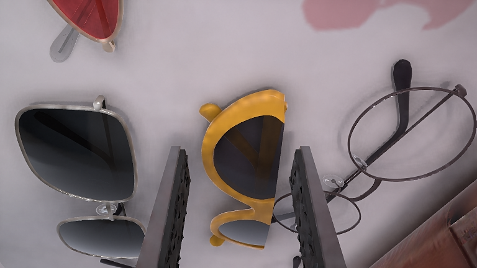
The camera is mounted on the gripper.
**4cm forward along the gripper axis — would that still leave it short of the spot at (74,84)? Reply YES or NO.**
NO

**Teleop check — nudging the hand 3cm forward, would it still be short of the spot at (158,95)? Reply YES or NO.**
NO

**What's the camera's distance to the square dark sunglasses at (56,144)? Roughly is fine. Tell me briefly.**
Roughly 14cm from the viewpoint.

**How far past the fingertips, in the pointing direction, is the spot at (155,150)? Roughly is fine. Tell me briefly.**
Close to 2cm.

**Determine how far the end effector tips are from the round glasses at (405,117). Roughly is fine. Tell me briefly.**
7cm in a straight line.

**To center the gripper on the square dark sunglasses at (56,144), go left or right? Answer in a sentence.**
I'm going with left.

